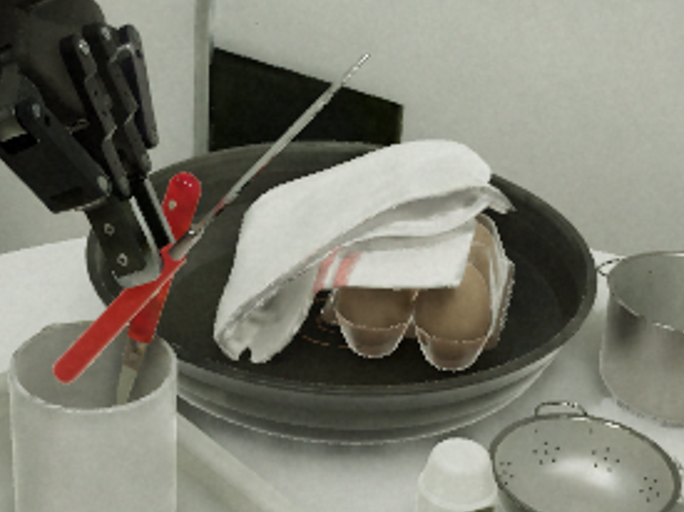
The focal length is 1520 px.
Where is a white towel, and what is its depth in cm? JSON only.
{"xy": [391, 192], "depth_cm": 91.5}
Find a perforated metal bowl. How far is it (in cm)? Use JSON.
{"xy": [548, 478], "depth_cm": 81.2}
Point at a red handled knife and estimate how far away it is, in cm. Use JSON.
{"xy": [110, 326], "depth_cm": 66.0}
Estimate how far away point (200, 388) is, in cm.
83.9
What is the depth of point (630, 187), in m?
1.17
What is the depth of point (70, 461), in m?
0.71
